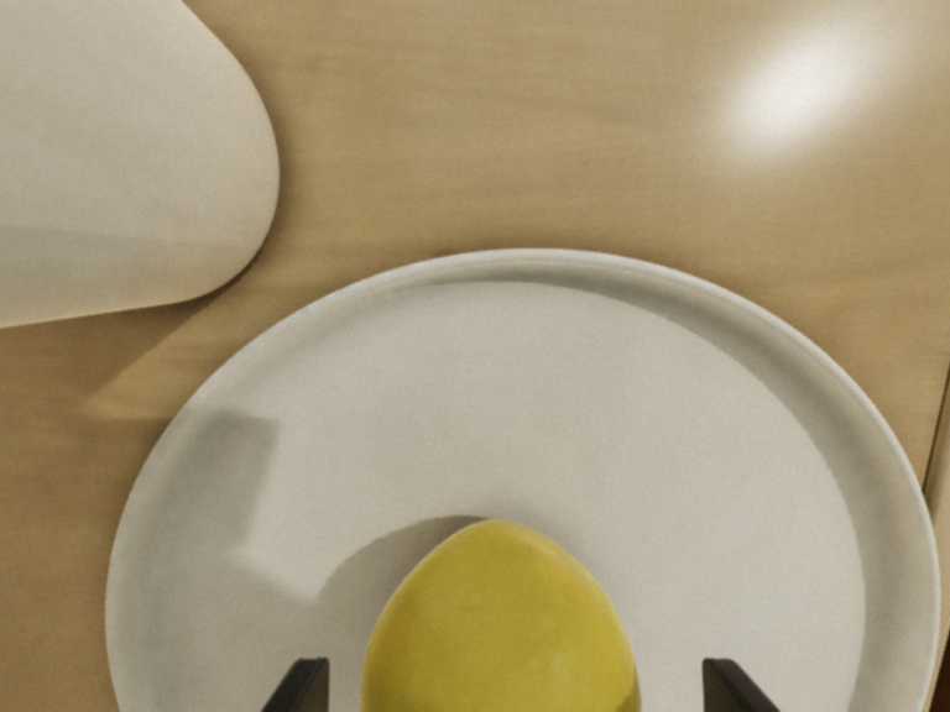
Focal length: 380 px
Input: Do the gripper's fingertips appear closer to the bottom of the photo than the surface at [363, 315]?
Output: Yes.
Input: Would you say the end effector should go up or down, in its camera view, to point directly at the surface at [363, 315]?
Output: Going by the hand-eye camera, the hand must shift toward the surface at [363, 315] up.
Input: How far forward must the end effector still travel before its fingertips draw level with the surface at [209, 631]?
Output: The remaining forward travel before the fingers are even with the surface at [209, 631] is 37 millimetres.
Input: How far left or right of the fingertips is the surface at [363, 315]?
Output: Relative to the jaws, the side-to-side position of the surface at [363, 315] is 45 millimetres to the left.
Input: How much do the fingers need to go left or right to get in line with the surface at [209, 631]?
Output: Lining my fingers up with the surface at [209, 631] takes a sideways move of 106 millimetres to the left.
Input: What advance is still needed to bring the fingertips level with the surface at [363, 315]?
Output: Projected onto the approach axis, the distance from the fingertips to the surface at [363, 315] comes to 8 millimetres.
